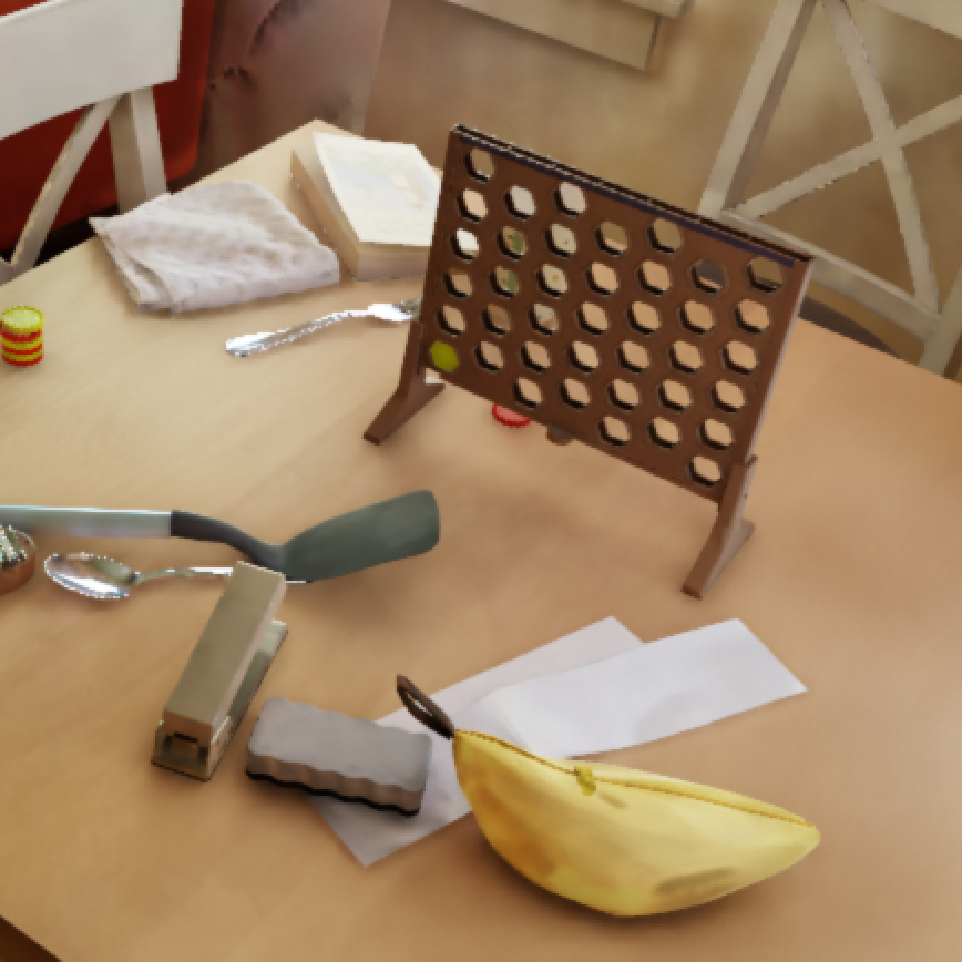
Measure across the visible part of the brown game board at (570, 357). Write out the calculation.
Actual span: about 25.9 cm
Endpoints: (421, 301), (760, 428)
Apparent span = sqrt((760 - 421)^2 + (428 - 301)^2) = 362 px
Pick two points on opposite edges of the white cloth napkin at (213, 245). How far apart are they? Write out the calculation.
Actual span: about 16.9 cm
Endpoints: (113, 265), (304, 228)
Apparent span = sqrt((304 - 113)^2 + (265 - 228)^2) = 195 px
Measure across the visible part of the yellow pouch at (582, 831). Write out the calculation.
Actual span: about 7.8 cm
Endpoints: (560, 895), (606, 764)
Apparent span = sqrt((606 - 560)^2 + (895 - 764)^2) = 139 px
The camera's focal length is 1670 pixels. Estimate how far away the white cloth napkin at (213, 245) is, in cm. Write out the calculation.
Distance = focal length * actual span / apparent span = 1670 * 16.9 / 195 = 144.7 cm
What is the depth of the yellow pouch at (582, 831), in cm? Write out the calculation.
Distance = focal length * actual span / apparent span = 1670 * 7.8 / 139 = 93.7 cm
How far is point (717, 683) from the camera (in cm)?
107.5
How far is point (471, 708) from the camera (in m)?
1.03
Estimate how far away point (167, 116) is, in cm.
247.5
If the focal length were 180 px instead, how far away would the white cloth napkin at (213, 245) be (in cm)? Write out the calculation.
Distance = focal length * actual span / apparent span = 180 * 16.9 / 195 = 15.6 cm
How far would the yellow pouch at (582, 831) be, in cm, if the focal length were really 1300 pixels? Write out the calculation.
Distance = focal length * actual span / apparent span = 1300 * 7.8 / 139 = 72.9 cm
